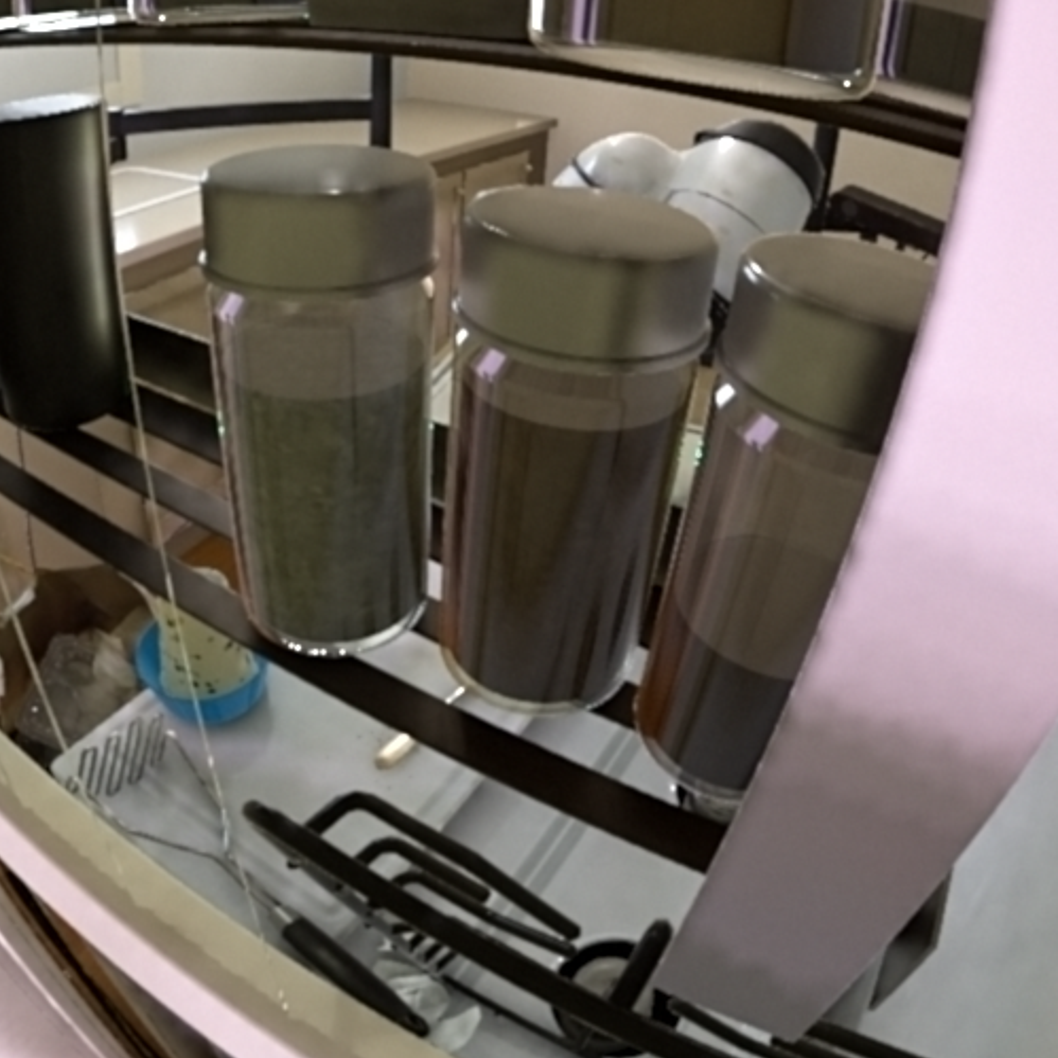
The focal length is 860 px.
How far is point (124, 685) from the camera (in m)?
0.921
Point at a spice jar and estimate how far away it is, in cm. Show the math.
Location: (560, 562)
Endpoints: (447, 438), (680, 466)
Apparent size = sqrt((680 - 447)**2 + (466 - 438)**2) = 235 px
Actual size ~ 4.1 cm
Depth = focal length * actual size / apparent size = 860 * 4.1 / 235 = 15.0 cm
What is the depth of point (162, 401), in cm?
27.2
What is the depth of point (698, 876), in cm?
64.2
